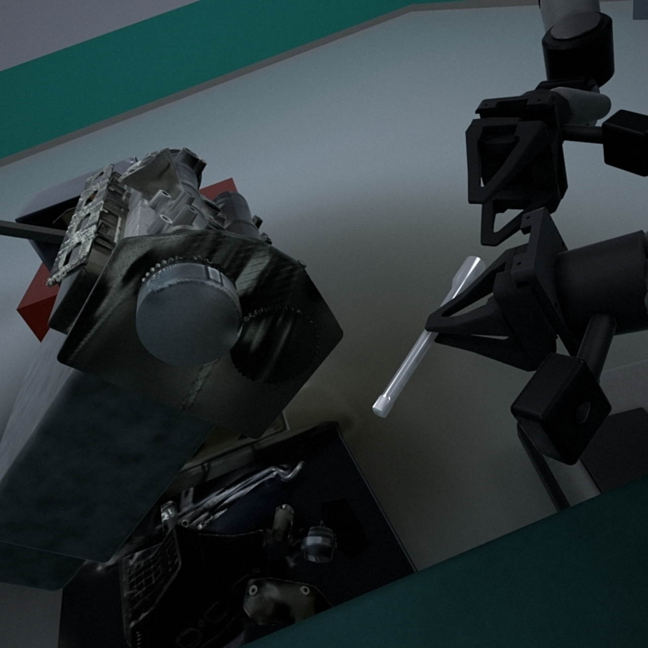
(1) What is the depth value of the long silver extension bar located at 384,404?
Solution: I'd estimate 364 mm.
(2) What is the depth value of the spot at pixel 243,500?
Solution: I'd estimate 1207 mm.
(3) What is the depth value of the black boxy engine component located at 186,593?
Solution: I'd estimate 985 mm.
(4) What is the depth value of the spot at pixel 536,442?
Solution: I'd estimate 279 mm.
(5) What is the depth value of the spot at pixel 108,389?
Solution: I'd estimate 525 mm.
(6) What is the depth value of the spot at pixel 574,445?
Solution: I'd estimate 270 mm.
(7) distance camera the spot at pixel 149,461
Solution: Approximately 584 mm.
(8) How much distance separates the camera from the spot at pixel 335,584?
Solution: Roughly 984 mm.
